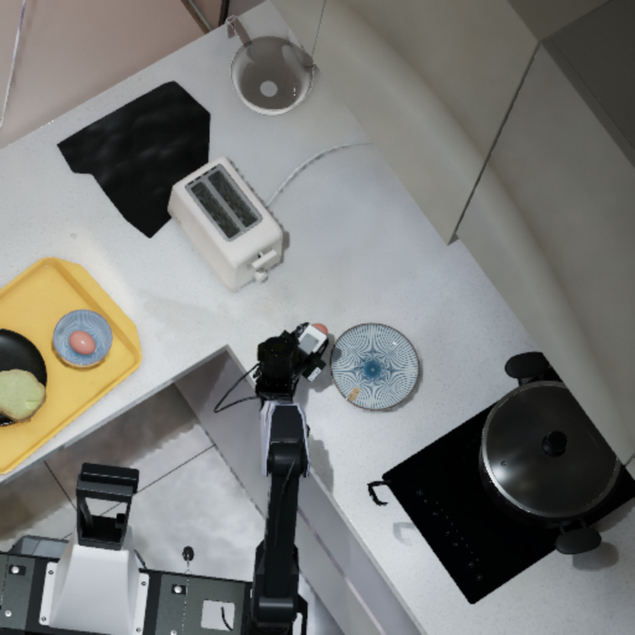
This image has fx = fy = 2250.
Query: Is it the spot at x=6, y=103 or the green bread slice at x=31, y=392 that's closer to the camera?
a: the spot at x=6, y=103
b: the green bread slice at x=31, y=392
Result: b: the green bread slice at x=31, y=392
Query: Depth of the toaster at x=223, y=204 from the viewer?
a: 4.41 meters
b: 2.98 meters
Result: a: 4.41 meters
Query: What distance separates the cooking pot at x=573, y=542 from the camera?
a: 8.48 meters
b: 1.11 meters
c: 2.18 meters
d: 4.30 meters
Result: d: 4.30 meters
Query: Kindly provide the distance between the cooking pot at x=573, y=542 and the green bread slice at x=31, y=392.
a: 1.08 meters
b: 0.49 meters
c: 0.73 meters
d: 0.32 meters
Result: a: 1.08 meters
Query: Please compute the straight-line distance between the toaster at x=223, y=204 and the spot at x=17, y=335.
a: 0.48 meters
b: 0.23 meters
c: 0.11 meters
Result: a: 0.48 meters
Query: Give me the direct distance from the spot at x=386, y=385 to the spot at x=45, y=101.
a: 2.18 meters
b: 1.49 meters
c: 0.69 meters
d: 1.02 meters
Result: b: 1.49 meters
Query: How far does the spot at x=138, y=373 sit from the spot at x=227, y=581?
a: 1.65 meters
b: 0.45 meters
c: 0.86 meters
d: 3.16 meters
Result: b: 0.45 meters
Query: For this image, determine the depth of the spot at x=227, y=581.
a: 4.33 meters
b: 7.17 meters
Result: a: 4.33 meters
